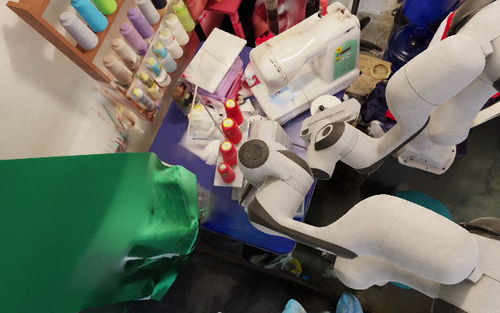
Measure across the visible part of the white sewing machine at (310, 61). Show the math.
True size: about 45.4 cm
Opposite edges: (253, 94), (360, 33)
Apparent size = sqrt((360 - 253)^2 + (94 - 33)^2) = 123 px
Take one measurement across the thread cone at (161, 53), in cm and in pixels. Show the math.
True size: about 14.8 cm
Opposite edges: (154, 43), (173, 71)
Apparent size = sqrt((173 - 154)^2 + (71 - 43)^2) = 34 px
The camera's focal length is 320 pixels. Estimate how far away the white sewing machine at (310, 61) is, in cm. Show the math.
Distance = focal length * true size / apparent size = 320 * 45.4 / 123 = 118.1 cm
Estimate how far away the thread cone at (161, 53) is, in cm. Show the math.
Distance = focal length * true size / apparent size = 320 * 14.8 / 34 = 139.3 cm
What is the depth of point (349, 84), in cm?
132.7
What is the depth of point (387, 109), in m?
1.547
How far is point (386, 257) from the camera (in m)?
0.534
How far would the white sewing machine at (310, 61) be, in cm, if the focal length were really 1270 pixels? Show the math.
Distance = focal length * true size / apparent size = 1270 * 45.4 / 123 = 468.8 cm
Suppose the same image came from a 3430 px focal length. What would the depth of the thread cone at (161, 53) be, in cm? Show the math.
Distance = focal length * true size / apparent size = 3430 * 14.8 / 34 = 1493.1 cm
